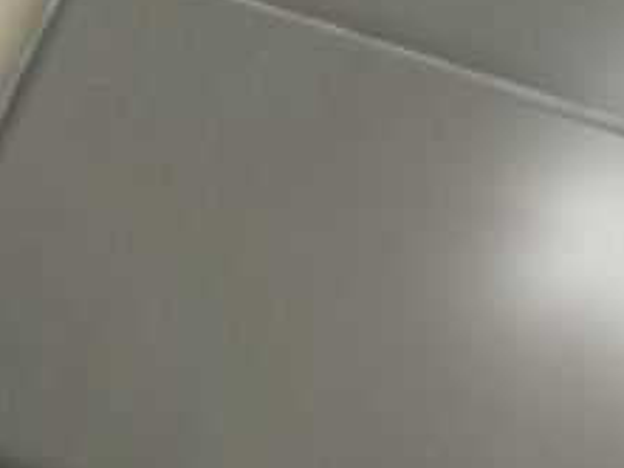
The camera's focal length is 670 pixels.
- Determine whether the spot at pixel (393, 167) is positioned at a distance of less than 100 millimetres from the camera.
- nope
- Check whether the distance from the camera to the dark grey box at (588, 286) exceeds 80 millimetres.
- yep
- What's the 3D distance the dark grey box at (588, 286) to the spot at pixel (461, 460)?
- approx. 43 millimetres
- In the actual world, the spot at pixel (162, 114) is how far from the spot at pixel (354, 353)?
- approx. 60 millimetres
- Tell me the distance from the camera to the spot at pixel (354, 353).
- approx. 123 millimetres
